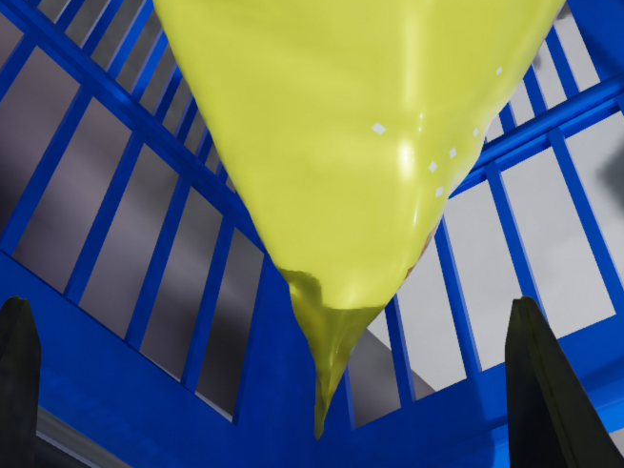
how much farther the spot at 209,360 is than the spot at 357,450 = 12 cm.
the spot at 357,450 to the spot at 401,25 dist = 13 cm.
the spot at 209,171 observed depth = 25 cm.
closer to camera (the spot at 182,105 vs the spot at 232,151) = The spot at 232,151.
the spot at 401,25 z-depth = 13 cm.
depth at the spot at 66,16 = 22 cm.
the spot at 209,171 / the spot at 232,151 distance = 10 cm.
